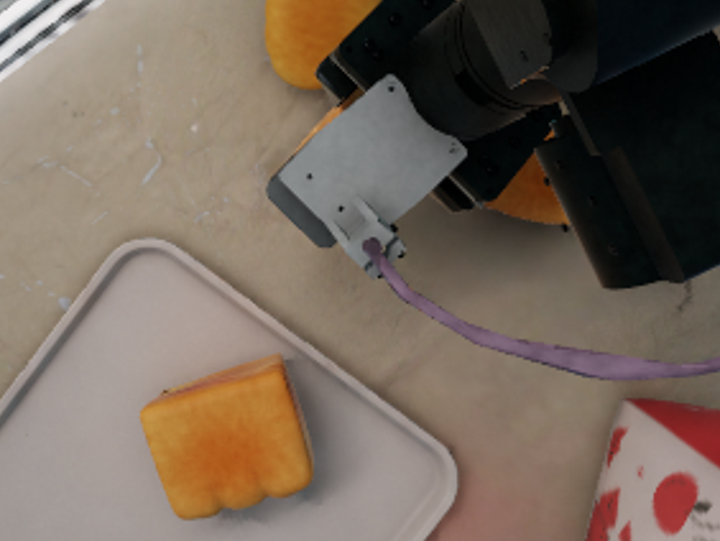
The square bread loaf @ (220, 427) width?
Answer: 9 cm
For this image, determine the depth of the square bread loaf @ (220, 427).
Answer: 44 cm
